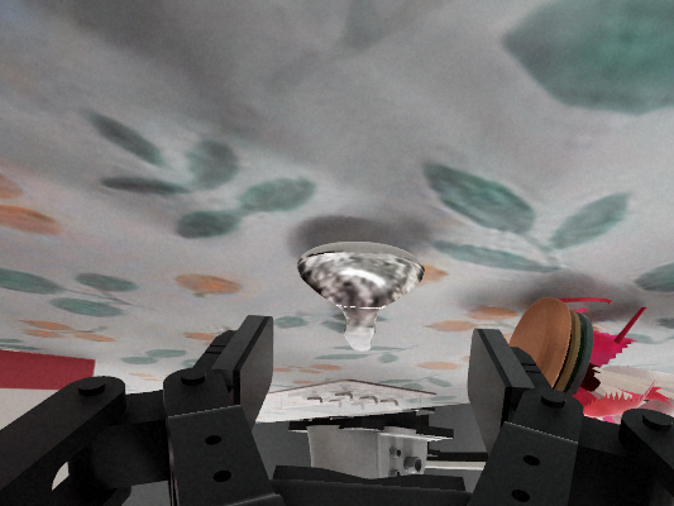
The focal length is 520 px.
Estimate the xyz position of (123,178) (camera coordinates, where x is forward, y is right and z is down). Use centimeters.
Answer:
(13.6, -5.4, -1.9)

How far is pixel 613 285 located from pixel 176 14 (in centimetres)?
16.9

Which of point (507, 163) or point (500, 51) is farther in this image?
point (507, 163)

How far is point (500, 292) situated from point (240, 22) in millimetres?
150

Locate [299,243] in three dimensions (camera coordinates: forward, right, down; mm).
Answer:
(168, -12, -3)

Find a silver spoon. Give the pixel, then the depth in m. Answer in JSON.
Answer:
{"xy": [390, 276], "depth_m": 0.179}

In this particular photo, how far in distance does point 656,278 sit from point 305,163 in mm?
134

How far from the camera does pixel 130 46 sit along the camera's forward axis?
9.2 centimetres

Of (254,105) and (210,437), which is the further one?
(254,105)

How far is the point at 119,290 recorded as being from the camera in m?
0.23

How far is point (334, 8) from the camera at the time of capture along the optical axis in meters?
0.08

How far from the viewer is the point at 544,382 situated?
12.5 centimetres

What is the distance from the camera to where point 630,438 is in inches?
3.84

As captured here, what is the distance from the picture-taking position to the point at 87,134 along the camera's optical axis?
0.388ft

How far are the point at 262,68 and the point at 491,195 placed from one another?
2.63 inches

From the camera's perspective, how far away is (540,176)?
12.2cm

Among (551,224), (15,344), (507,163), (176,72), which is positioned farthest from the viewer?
(15,344)

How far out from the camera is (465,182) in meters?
0.13
